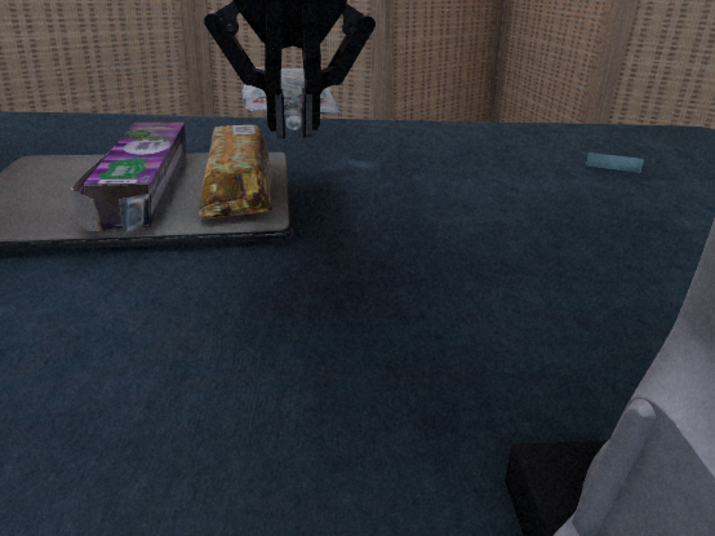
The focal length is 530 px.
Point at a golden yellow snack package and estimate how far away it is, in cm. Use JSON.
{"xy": [232, 193], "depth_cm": 47.9}
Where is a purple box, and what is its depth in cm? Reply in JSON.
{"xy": [161, 147], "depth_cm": 52.2}
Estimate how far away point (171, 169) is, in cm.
53.4
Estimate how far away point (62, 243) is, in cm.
43.7
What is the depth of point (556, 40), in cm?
137.5
